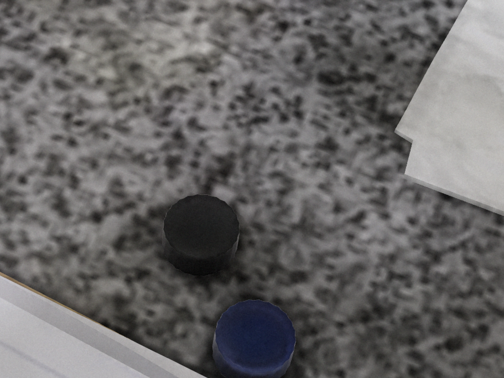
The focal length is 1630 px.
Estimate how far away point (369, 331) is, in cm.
53.7
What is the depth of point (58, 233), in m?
0.543
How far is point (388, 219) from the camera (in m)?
0.557
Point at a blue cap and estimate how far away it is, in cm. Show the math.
Position in the image: (248, 341)
Opposite edges: (214, 334), (293, 353)
Span in the image = √((293 − 214)² + (353 − 334)²) = 81 px
Actual span ≈ 2.6 cm
Depth = focal length × actual span ÷ span in the image = 1630 × 2.6 ÷ 81 = 52.3 cm
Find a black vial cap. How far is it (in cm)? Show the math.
Position in the image: (192, 246)
Opposite edges: (200, 194), (200, 276)
Span in the image = 276 − 194 = 82 px
Actual span ≈ 2.7 cm
Depth = focal length × actual span ÷ span in the image = 1630 × 2.7 ÷ 82 = 53.7 cm
